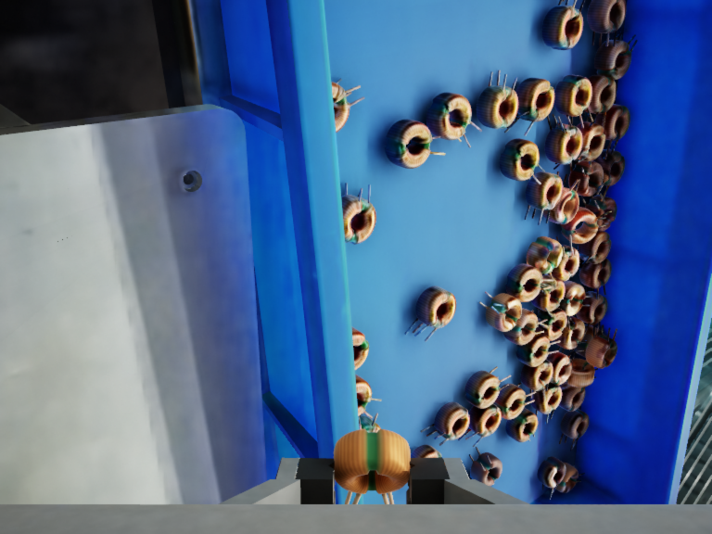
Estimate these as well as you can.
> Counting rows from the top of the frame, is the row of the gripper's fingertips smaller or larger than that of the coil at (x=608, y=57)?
larger
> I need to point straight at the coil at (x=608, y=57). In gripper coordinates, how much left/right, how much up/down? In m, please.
0.137 to the right and 0.154 up
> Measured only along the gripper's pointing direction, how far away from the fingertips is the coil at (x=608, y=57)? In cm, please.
21.3
